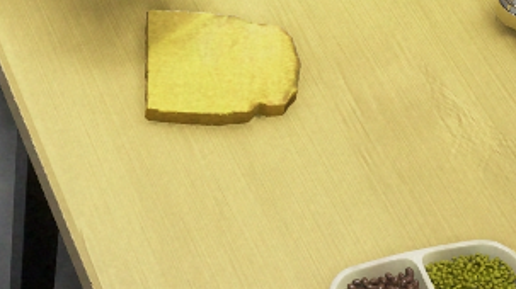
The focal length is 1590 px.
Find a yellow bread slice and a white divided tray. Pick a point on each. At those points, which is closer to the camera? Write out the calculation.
Yellow bread slice: pixel (269, 68), depth ≈ 129.3 cm
White divided tray: pixel (336, 286), depth ≈ 115.2 cm
Depths: 115.2 < 129.3
Closer to the camera: white divided tray
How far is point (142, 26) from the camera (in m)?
1.333
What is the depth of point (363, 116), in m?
1.288
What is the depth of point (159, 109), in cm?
125.5
